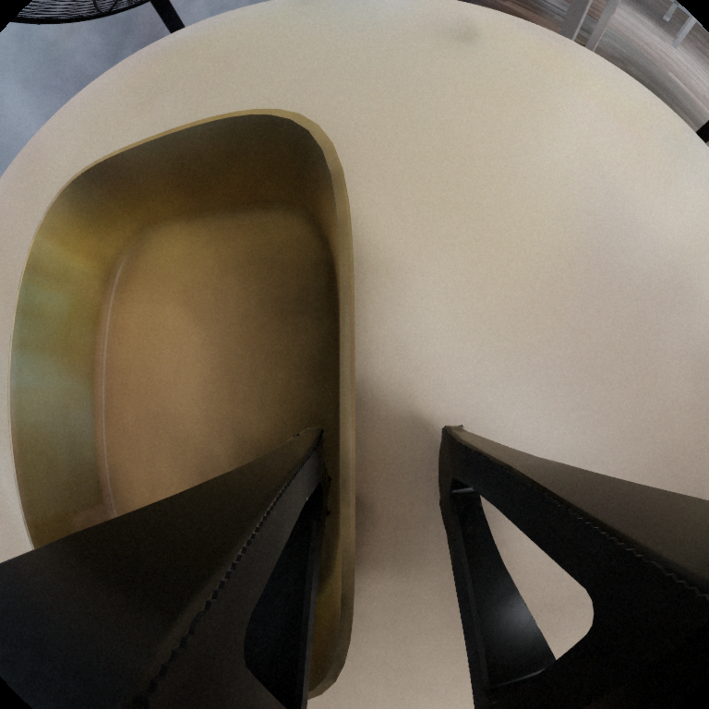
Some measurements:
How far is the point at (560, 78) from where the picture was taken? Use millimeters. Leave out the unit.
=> 110
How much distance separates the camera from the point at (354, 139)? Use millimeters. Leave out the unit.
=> 114
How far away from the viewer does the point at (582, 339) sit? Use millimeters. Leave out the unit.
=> 100
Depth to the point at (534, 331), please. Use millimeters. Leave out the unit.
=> 102
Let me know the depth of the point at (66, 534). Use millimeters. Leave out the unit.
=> 80
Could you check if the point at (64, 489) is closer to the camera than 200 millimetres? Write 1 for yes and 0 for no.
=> 1
